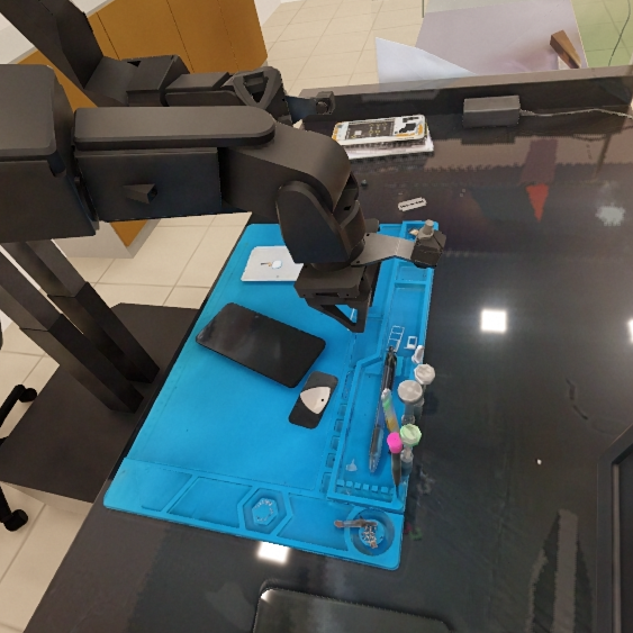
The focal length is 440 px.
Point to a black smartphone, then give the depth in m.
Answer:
[276,346], 0.532 m

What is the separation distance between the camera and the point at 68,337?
0.950m

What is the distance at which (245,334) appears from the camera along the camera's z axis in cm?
55.4

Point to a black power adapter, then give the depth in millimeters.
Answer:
(493, 107), 766 millimeters

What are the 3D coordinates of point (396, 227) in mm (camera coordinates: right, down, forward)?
(118, -131, 648)

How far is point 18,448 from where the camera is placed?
3.811ft

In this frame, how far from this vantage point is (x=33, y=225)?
34.1cm

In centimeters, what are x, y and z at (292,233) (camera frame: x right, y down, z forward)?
(-2.1, -7.3, 38.6)

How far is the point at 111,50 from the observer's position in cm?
184.3

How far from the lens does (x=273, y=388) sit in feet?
1.648

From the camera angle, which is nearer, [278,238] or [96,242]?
[278,238]

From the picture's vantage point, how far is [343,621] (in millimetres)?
337

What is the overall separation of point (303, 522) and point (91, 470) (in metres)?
0.885

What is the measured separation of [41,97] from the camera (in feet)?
0.991

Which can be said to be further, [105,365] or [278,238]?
[105,365]

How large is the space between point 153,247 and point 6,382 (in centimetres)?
80.7

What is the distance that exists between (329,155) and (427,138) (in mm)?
482

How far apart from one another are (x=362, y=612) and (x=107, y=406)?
1022 mm

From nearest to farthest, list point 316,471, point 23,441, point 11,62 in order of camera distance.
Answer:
point 316,471
point 23,441
point 11,62

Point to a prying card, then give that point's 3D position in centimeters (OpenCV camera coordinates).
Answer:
[307,419], at (-1.0, 11.1, 46.5)
